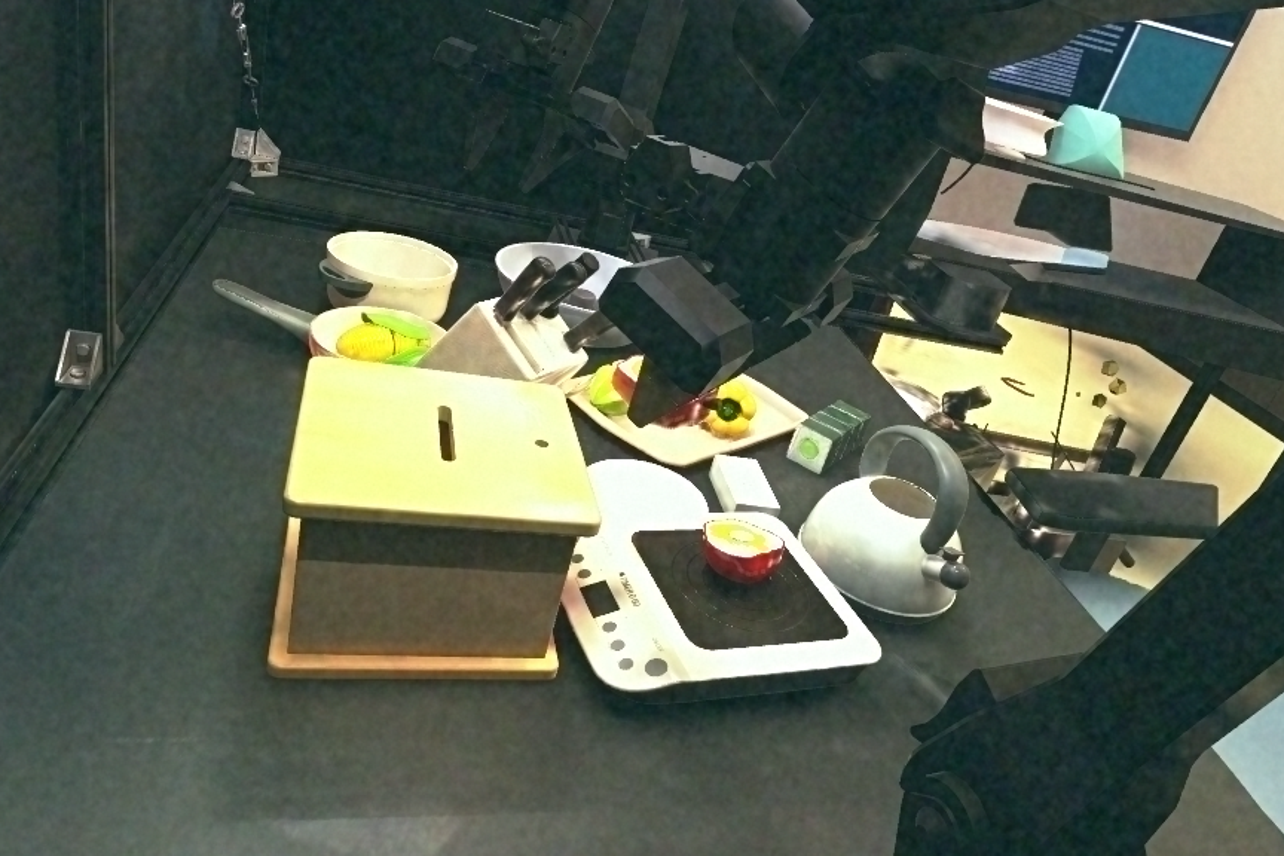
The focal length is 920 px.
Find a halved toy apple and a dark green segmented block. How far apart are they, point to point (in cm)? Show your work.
Halved toy apple: at (761, 552), depth ≈ 56.8 cm
Dark green segmented block: at (809, 446), depth ≈ 82.0 cm
Difference in the image plane ≈ 8.7 cm
Depth difference = 82.0 - 56.8 = 25.2 cm
Distance = √(difference in the image plane² + depth difference²) = √(8.7² + 25.2²) = 26.7 cm
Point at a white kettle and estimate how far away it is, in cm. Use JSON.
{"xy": [901, 574], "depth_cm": 63.3}
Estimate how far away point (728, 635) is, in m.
0.54
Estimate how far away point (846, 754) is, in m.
0.53
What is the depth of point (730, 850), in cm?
44.6
